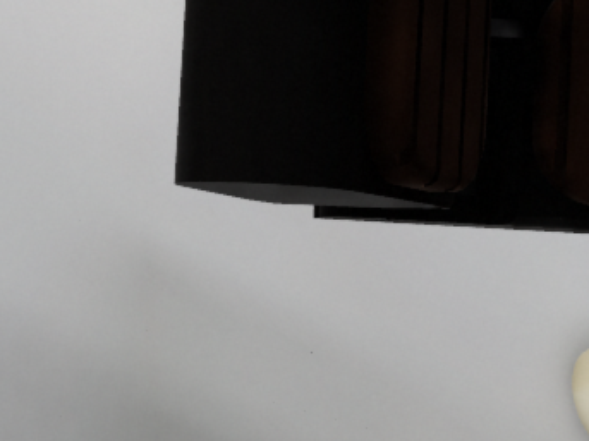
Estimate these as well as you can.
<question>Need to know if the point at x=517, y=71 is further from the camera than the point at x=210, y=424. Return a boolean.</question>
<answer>False</answer>
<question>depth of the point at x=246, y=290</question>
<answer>14.0in</answer>
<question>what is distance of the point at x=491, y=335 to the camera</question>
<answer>16.5in</answer>
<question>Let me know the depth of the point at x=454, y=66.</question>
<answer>2.2in</answer>
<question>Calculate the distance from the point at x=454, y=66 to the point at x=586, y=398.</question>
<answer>15.6in</answer>
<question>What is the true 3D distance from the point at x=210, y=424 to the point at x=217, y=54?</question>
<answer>11.5in</answer>
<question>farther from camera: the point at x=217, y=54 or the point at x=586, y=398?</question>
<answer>The point at x=586, y=398</answer>
